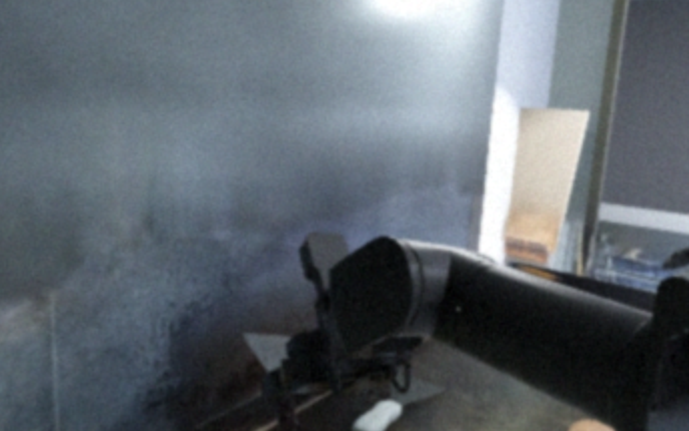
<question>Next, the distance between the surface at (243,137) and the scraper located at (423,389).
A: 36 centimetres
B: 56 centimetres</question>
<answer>B: 56 centimetres</answer>
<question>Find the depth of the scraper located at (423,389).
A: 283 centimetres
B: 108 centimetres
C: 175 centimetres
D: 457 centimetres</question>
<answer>B: 108 centimetres</answer>
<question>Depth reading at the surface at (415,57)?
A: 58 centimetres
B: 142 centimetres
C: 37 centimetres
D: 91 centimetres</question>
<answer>B: 142 centimetres</answer>
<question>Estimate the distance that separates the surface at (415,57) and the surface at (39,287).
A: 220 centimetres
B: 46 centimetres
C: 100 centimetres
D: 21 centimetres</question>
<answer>C: 100 centimetres</answer>
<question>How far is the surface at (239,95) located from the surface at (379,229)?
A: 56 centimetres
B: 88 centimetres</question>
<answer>A: 56 centimetres</answer>
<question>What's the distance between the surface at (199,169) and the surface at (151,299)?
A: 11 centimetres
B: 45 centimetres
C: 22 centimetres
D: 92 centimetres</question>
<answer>C: 22 centimetres</answer>
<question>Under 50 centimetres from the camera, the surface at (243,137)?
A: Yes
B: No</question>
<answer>B: No</answer>
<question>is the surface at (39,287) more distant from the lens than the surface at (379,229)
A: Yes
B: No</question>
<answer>B: No</answer>
